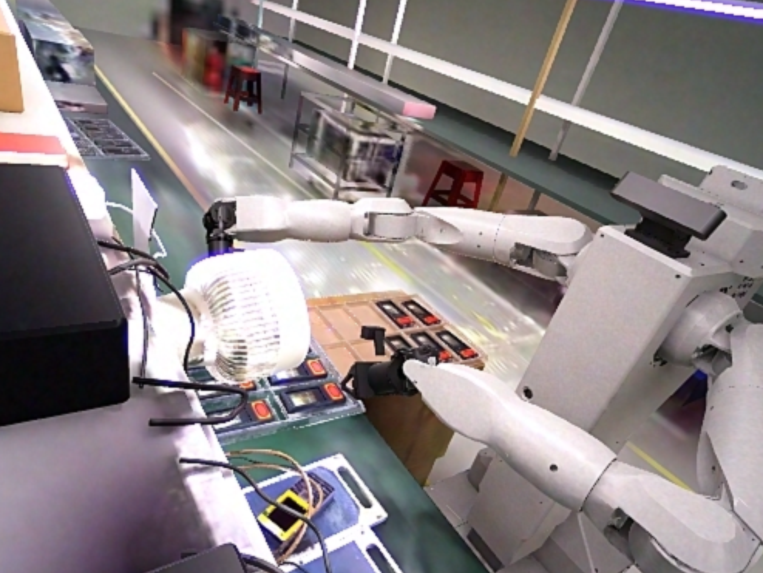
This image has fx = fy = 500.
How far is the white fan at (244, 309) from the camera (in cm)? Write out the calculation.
Physical size ≈ 14.4 cm
Endpoints: (236, 253), (254, 379)
Apparent size = √((254 - 236)² + (379 - 253)²) = 127 px
Distance from the camera = focal length × physical size / apparent size = 500 × 14.4 / 127 = 56.7 cm
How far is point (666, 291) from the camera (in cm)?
84.0
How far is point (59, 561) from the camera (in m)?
0.243
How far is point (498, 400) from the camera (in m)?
0.740
